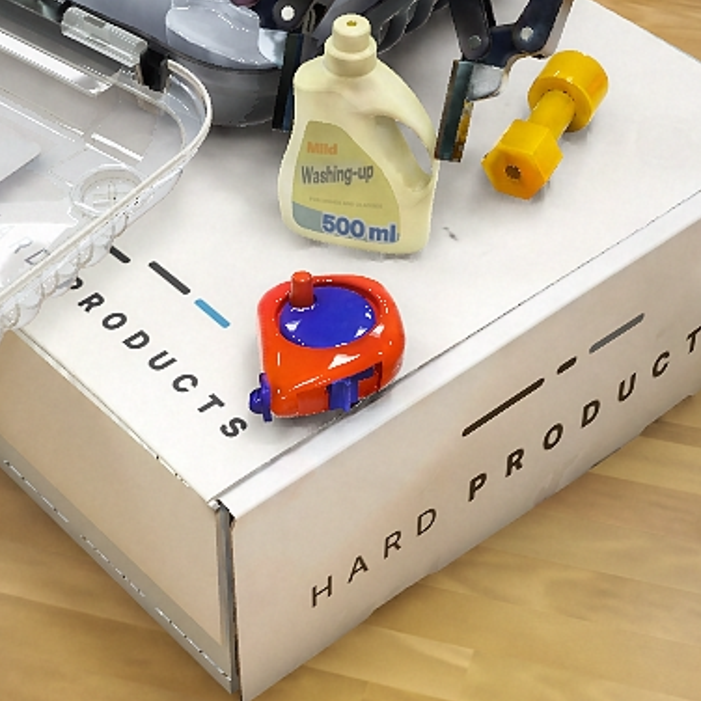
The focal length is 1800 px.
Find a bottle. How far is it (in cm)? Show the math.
Position in the image: (358, 202)
Edges: (294, 122), (436, 144)
Span in the image = √((436 - 294)² + (144 - 122)²) = 144 px
Actual span ≈ 5.4 cm
Distance = focal length · actual span / span in the image = 1800 · 5.4 / 144 = 67.5 cm
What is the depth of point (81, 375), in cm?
67.5
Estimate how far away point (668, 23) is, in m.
1.01
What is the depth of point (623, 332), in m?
0.73
